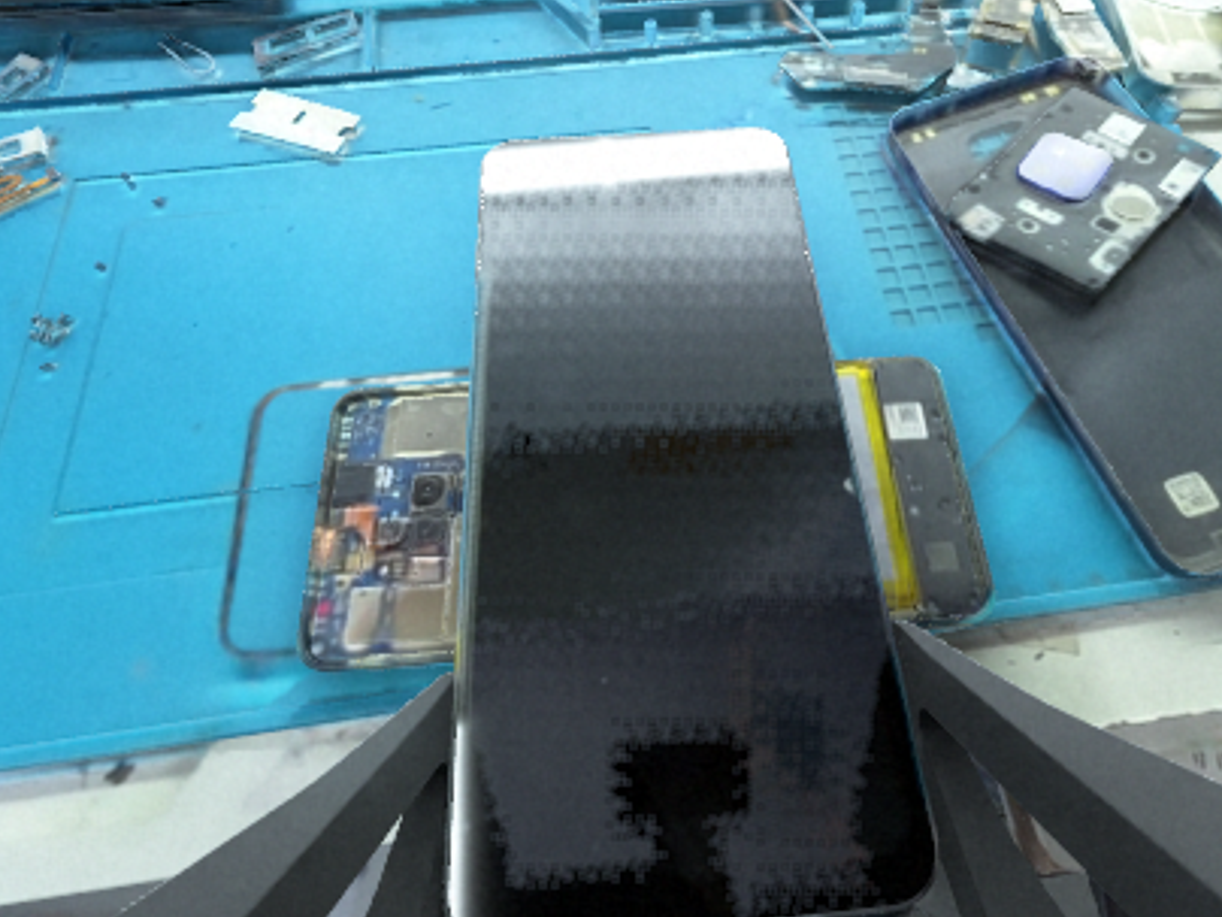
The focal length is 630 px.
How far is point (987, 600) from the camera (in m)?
0.151
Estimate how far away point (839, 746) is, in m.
0.102
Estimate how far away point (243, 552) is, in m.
0.164
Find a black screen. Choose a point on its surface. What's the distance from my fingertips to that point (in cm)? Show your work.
Where the fingertips would meet: pixel (680, 674), depth ≈ 11.4 cm
Black screen: pixel (685, 573), depth ≈ 11.3 cm
Ahead = object depth - fingertip depth = 11.3 - 11.4 = -0.1 cm
Right of the fingertips ≈ 0.1 cm
Down from the fingertips ≈ -1.8 cm
Distance = √(ahead² + right² + down²) = √((-0.1)² + 0.1² + (-1.8)²) = 1.8 cm
